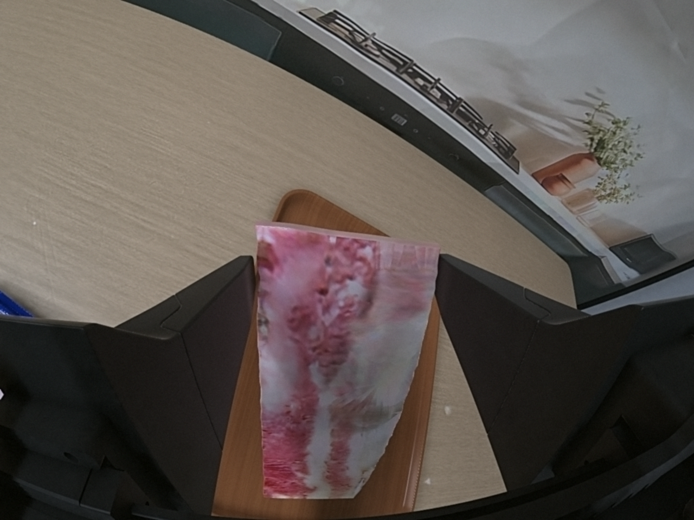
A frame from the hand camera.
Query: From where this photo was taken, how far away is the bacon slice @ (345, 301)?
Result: 0.11 m
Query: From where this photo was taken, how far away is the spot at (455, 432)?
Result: 0.44 m
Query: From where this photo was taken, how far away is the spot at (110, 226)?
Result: 0.30 m
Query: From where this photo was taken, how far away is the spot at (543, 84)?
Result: 0.43 m
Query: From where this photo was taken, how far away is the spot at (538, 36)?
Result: 0.37 m
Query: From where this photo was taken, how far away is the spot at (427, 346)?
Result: 0.46 m
